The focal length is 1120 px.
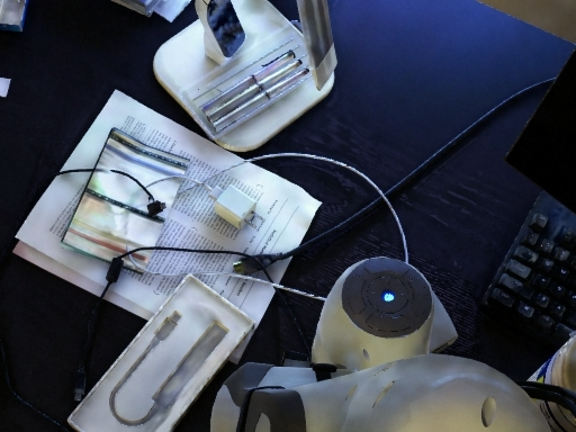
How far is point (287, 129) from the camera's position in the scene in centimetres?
133.2

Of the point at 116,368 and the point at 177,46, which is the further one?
the point at 177,46

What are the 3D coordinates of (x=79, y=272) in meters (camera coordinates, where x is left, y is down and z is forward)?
(0.231, 0.063, 1.242)

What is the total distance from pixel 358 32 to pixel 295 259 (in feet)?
1.025

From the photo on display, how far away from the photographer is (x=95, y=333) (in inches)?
48.06

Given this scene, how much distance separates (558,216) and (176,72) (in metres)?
0.478

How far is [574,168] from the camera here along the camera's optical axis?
1151 millimetres

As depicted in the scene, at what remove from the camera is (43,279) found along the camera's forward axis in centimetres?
124.1

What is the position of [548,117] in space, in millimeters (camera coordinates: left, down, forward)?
(-260, -98, 1121)

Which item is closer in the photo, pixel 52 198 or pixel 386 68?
pixel 52 198

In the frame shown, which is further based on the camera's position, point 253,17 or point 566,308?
point 253,17

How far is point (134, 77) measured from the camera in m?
1.346

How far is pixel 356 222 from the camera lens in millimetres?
1292

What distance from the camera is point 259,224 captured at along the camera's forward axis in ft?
4.196

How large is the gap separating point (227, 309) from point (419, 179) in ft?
0.919

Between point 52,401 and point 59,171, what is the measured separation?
0.268 meters

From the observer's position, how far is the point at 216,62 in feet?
4.427

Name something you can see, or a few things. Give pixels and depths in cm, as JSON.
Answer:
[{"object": "dark cable", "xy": [518, 95], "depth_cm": 136.1}, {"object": "white charger block", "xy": [240, 212], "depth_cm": 125.1}, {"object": "flat striped rectangle", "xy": [108, 219], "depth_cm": 126.2}, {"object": "black cable", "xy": [115, 267], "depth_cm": 123.2}, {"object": "flat box", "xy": [205, 341], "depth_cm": 121.9}, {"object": "silver rod", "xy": [246, 83], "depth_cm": 132.0}]
